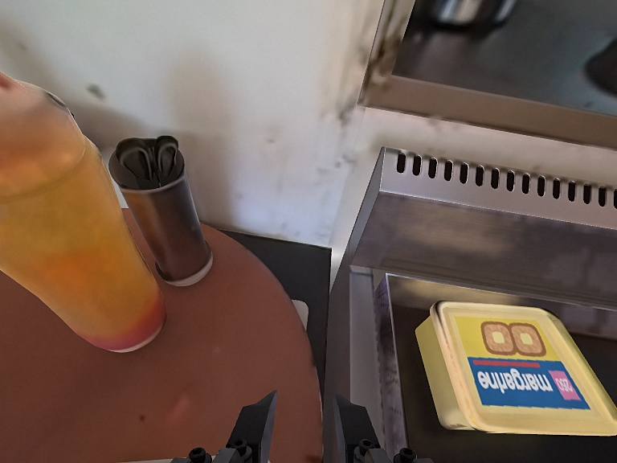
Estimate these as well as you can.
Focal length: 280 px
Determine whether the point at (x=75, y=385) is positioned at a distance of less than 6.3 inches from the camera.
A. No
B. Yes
A
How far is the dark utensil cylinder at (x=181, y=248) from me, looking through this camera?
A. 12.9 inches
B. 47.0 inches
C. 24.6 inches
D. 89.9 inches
A
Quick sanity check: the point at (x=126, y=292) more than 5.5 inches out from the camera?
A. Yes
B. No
A
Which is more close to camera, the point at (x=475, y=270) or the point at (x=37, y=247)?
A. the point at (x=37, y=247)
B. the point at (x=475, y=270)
A
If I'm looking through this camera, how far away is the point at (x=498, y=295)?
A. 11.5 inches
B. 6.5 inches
A
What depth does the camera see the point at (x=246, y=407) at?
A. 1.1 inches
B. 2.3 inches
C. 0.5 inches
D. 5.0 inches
D
